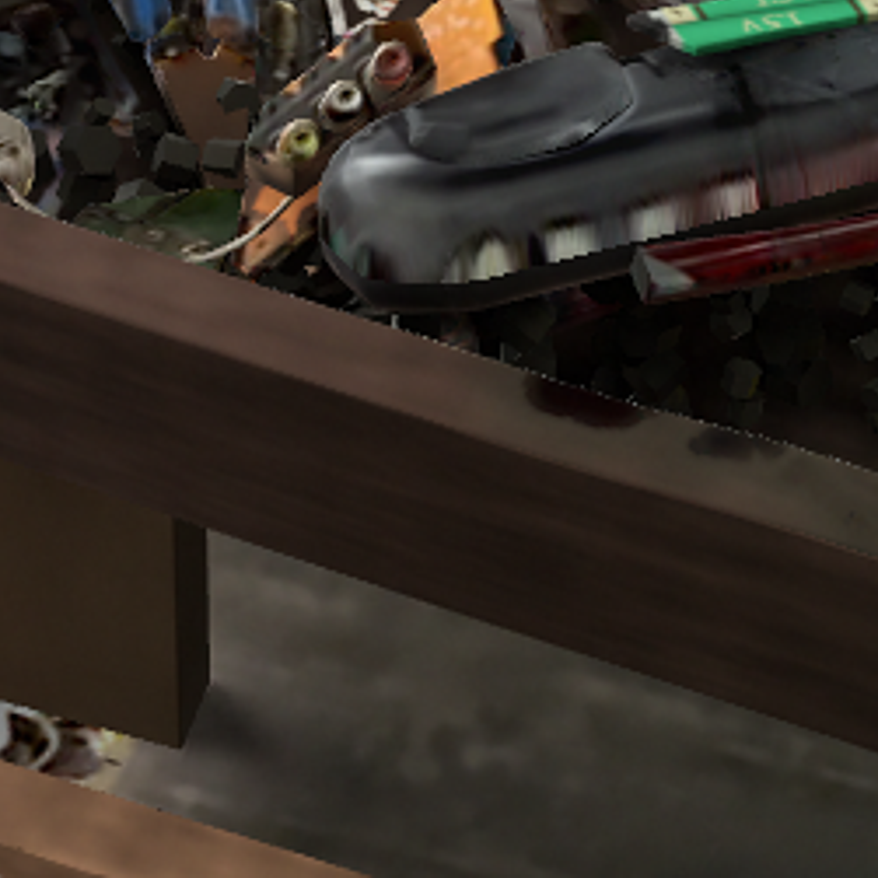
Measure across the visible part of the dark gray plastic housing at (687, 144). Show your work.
Actual span: about 5.2 cm
Opposite edges: (653, 10), (711, 237)
Span in the image = sqrt((711 - 653)^2 + (237 - 10)^2) = 234 px
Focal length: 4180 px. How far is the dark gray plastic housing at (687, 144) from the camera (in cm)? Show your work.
Distance = focal length * actual span / span in the image = 4180 * 5.2 / 234 = 92.9 cm
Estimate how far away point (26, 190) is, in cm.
96.4
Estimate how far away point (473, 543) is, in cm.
90.3
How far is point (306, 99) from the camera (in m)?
0.922
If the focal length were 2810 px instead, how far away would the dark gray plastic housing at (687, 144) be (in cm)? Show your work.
Distance = focal length * actual span / span in the image = 2810 * 5.2 / 234 = 62.4 cm
